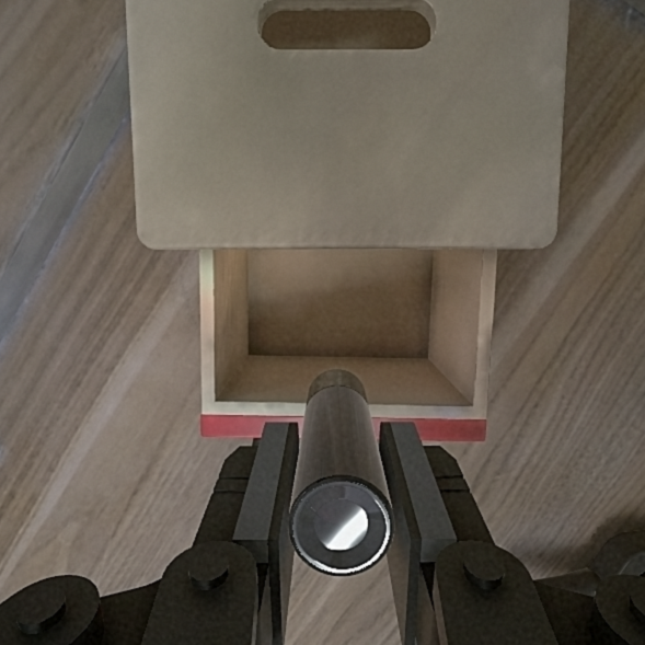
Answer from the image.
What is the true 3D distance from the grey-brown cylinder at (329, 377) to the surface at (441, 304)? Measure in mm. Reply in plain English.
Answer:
That's roughly 121 mm.
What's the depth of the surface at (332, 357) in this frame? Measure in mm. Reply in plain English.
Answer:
279 mm.
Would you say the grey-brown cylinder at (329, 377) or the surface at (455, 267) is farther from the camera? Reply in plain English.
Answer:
The surface at (455, 267) is further away.
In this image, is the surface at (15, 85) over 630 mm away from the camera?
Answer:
No
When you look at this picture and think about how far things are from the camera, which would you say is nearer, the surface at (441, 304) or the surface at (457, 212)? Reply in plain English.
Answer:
I'd say the surface at (457, 212).
